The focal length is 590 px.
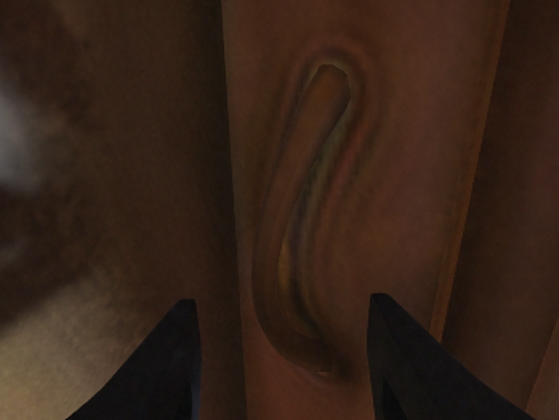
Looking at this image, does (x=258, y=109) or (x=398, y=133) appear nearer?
(x=398, y=133)

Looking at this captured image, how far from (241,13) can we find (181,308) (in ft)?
0.18

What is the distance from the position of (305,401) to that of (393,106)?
0.09 m

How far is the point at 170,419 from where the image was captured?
82 millimetres

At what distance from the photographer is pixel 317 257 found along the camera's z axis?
0.407ft

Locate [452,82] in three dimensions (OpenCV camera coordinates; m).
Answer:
(0.025, -0.018, 0.085)

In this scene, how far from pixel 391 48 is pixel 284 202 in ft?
0.10

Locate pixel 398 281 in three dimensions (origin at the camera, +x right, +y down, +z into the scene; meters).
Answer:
(0.022, 0.013, 0.110)

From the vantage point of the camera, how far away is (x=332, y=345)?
13.4 centimetres

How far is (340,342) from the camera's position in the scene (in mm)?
131

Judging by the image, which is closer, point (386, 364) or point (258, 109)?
point (386, 364)

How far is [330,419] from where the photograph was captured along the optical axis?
0.15 meters

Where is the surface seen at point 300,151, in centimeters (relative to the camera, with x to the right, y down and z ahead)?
(0.3, -1.0, 9.8)

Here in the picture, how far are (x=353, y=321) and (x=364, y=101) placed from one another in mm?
49

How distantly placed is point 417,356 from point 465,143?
0.03 meters

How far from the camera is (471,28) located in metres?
0.08

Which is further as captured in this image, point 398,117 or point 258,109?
point 258,109

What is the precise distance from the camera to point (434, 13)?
3.24 inches

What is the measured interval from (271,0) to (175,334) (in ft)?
0.19

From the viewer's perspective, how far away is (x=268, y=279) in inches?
4.18

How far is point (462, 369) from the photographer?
0.08 m
